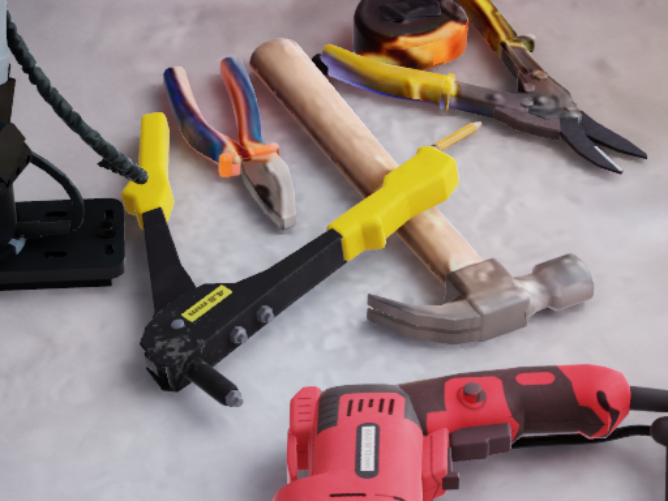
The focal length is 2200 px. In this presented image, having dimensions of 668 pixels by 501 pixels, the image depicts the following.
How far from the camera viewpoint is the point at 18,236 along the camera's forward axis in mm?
1424

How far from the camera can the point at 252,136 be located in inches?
59.81

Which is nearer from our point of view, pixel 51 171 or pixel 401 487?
pixel 401 487

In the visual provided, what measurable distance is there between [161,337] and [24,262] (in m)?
0.120

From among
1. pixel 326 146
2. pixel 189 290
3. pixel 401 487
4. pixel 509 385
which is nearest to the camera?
pixel 401 487

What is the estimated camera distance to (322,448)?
1239 mm

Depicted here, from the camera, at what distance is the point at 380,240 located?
1.416 m

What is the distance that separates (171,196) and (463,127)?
21.9 centimetres

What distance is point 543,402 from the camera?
1.290 metres

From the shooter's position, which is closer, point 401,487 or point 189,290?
point 401,487

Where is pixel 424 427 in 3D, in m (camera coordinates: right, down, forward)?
(0.052, 0.102, 1.271)

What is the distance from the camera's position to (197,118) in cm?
153.4

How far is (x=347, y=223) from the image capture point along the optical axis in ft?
4.624

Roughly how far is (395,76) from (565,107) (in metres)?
0.123

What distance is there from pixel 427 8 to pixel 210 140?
204mm

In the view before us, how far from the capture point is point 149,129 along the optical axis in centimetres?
151.7

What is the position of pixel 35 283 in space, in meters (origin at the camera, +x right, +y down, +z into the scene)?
(-0.192, 0.021, 1.422)
